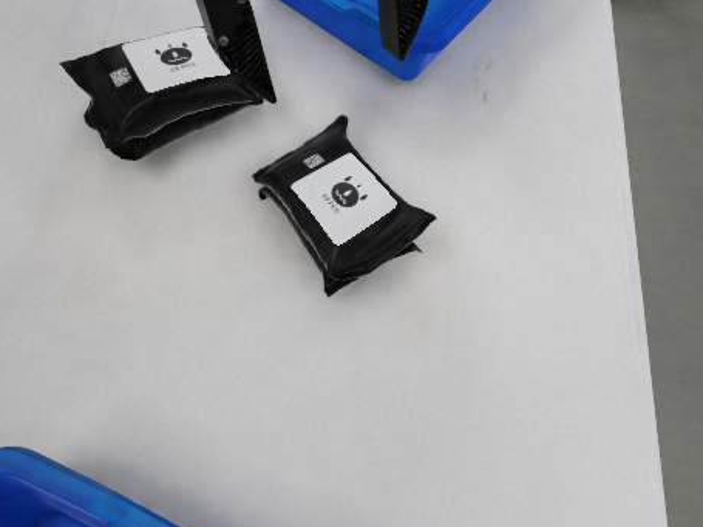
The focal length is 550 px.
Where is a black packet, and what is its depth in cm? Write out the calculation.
Location: (153, 76)
Edges: (147, 38), (173, 120)
Apparent size = √((173 − 147)² + (120 − 38)²) = 86 px
Real size ≈ 6.7 cm
Depth = focal length × real size ÷ apparent size = 550 × 6.7 ÷ 86 = 42.8 cm
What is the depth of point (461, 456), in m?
0.388
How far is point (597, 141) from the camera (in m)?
0.526
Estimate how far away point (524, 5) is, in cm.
59.2
